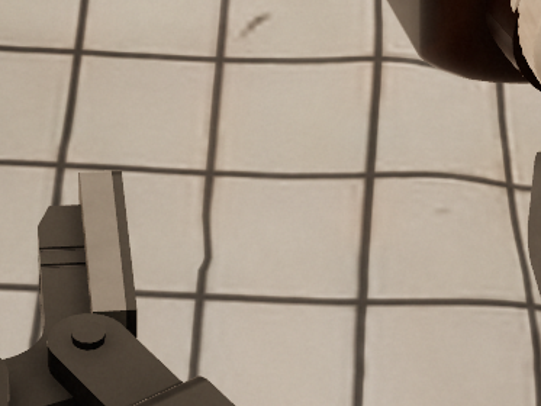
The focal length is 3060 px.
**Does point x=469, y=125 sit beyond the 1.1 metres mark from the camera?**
no

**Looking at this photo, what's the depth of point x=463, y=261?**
0.750 metres

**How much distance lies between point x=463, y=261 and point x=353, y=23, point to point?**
0.100 metres

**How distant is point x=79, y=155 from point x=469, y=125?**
0.101 metres

